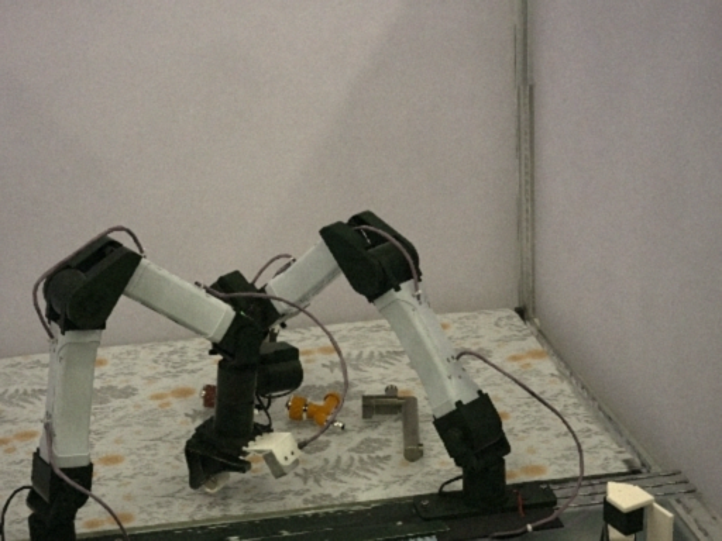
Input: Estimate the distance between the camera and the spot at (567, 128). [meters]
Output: 3.06 m
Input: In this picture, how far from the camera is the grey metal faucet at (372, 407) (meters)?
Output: 2.92 m
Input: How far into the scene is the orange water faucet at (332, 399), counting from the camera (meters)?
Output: 2.96 m
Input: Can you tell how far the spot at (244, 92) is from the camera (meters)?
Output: 3.16 m
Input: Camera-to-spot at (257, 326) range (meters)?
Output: 2.56 m
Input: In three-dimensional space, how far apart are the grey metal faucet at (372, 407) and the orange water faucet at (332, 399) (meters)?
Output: 0.07 m
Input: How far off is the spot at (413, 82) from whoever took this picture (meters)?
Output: 3.22 m
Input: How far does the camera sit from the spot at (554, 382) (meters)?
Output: 3.04 m
